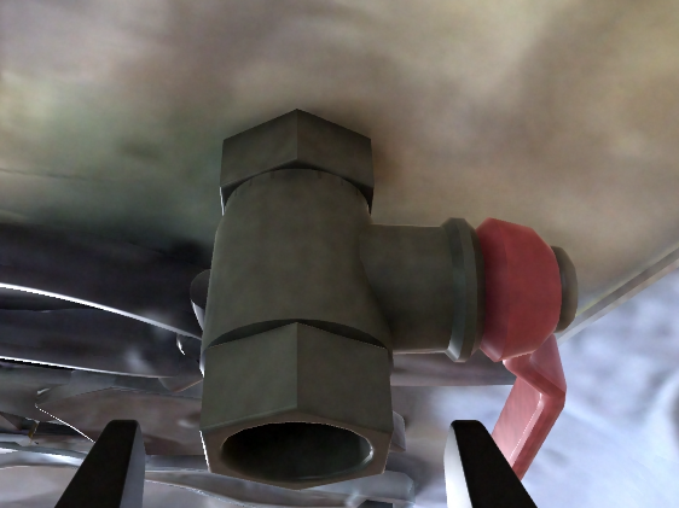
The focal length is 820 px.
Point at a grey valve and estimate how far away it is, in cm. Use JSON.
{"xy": [283, 408], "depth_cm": 10.3}
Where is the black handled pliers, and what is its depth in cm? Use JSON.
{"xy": [135, 284], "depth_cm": 16.0}
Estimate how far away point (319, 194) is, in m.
0.126
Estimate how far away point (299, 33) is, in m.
0.123
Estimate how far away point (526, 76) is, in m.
0.125
